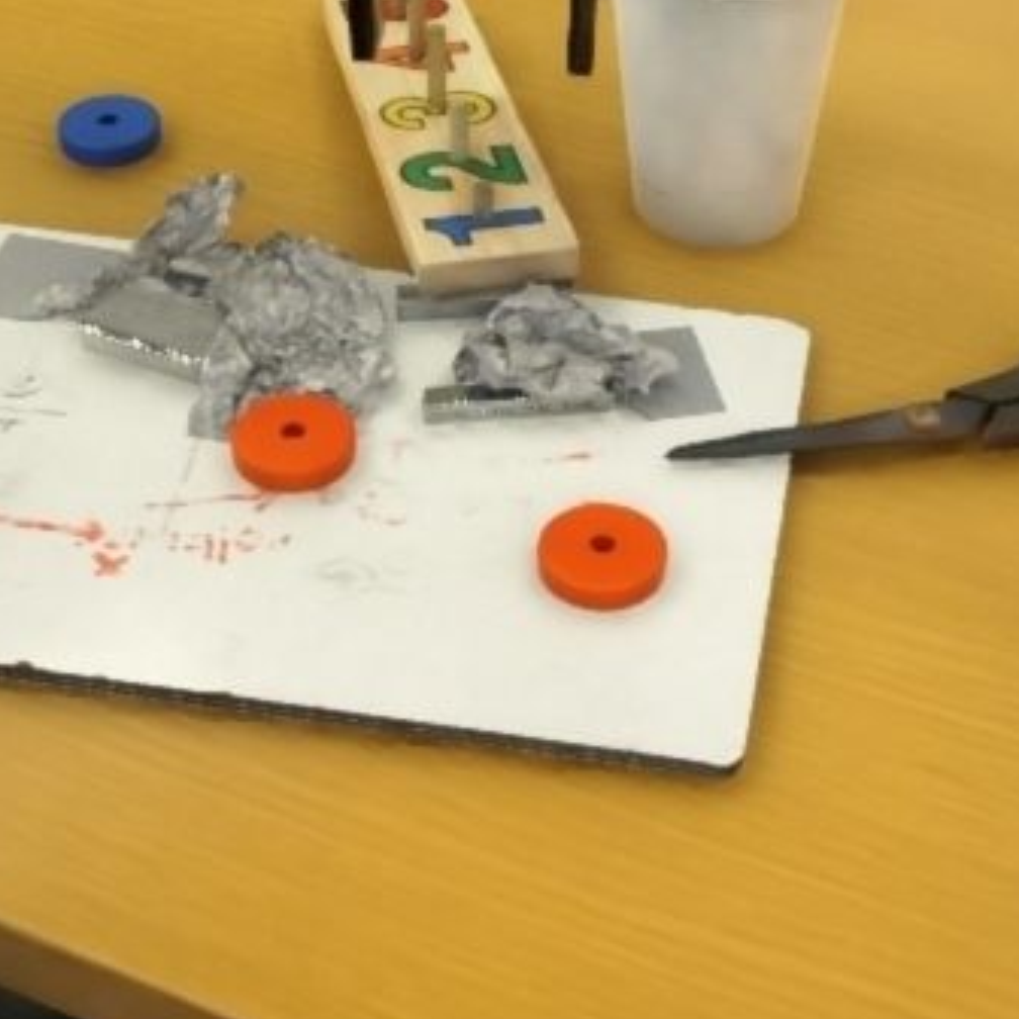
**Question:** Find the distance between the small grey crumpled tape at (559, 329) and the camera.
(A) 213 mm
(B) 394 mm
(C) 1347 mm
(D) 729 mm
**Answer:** (D) 729 mm

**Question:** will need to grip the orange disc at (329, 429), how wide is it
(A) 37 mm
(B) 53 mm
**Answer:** (A) 37 mm

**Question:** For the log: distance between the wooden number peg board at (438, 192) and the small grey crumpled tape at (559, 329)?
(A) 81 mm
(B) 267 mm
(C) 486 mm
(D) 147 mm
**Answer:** (A) 81 mm

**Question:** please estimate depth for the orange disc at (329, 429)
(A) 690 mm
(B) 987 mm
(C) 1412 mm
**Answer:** (A) 690 mm

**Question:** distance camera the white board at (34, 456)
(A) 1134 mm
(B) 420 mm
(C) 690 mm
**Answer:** (C) 690 mm

